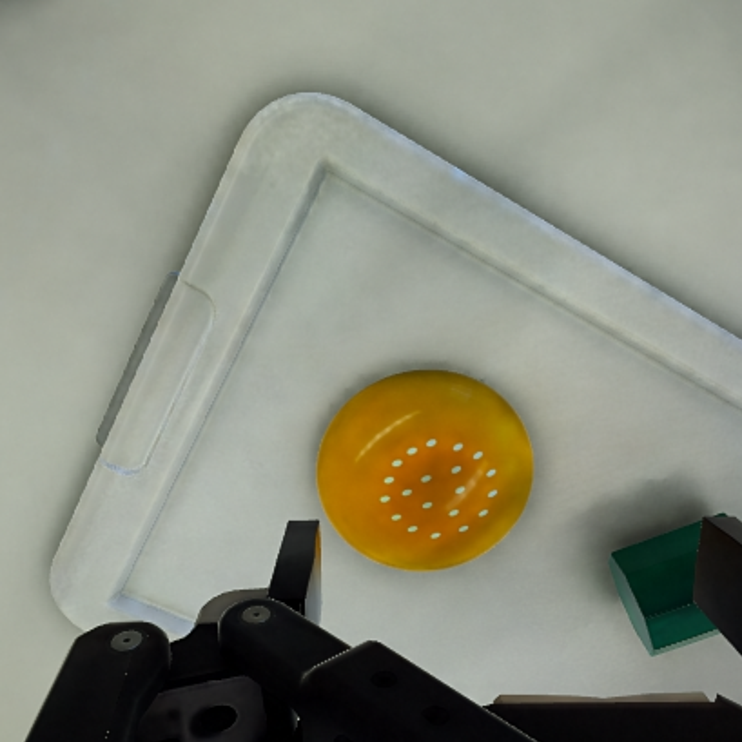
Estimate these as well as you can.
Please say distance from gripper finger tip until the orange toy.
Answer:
Roughly 0.047 m.
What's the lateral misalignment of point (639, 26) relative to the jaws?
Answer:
0.045 m to the right.
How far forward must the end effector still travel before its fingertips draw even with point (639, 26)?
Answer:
Roughly 0.061 m.
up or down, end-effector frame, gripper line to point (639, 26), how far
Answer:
0.125 m up.
